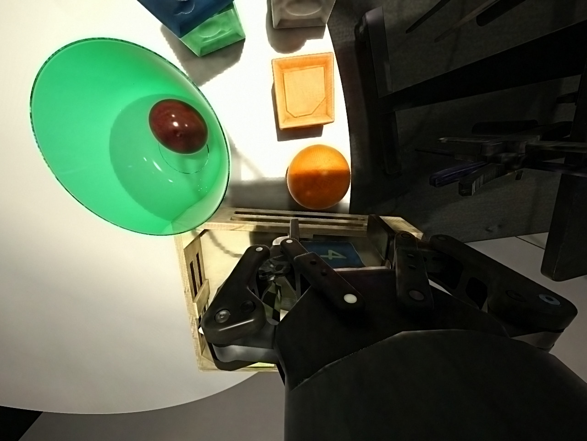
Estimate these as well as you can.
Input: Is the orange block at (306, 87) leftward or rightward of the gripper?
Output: It's left for the orange block at (306, 87).
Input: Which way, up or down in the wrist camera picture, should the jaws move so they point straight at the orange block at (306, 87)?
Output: In the picture, up.
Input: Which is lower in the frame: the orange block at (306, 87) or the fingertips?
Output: In the frame, the fingertips appear lower than the orange block at (306, 87).
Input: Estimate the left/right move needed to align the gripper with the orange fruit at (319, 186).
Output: That's 0.8 cm left.
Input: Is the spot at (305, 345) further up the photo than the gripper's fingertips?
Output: No.
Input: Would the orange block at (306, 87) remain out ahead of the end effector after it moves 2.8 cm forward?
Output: Yes.
